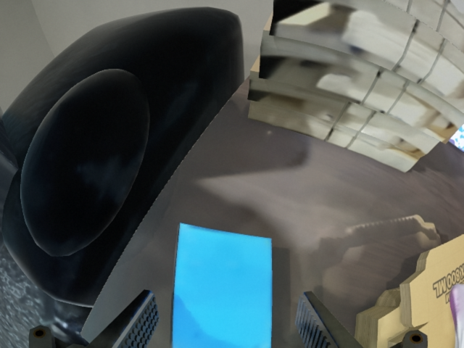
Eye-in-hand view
For the fingertips to meet the point at (288, 85), what sideways, vertical and forward/back shift is required (cm)? Return JSON. Count right and up and forward as positive.
Answer: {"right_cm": 6.4, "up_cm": 17.6, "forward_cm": 9.3}
how far ahead along the gripper direction is the point at (192, 267)
(Unit: cm) Return JSON.
Answer: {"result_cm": 1.5}
up or down in the cam view to aim at the point at (385, 144)
Return JSON.
Answer: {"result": "up"}
how far left right up down to get on the point at (192, 267)
(Unit: cm) Return JSON. Count right and up as positive.
Answer: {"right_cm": -2.3, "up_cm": 1.7}
What is the remaining forward travel for the fingers to reach the point at (385, 144) (cm)? Return JSON.
Answer: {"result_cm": 10.7}
Identify whether the point at (385, 144) is left or right of the gripper in the image. Return JSON.
Answer: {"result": "right"}
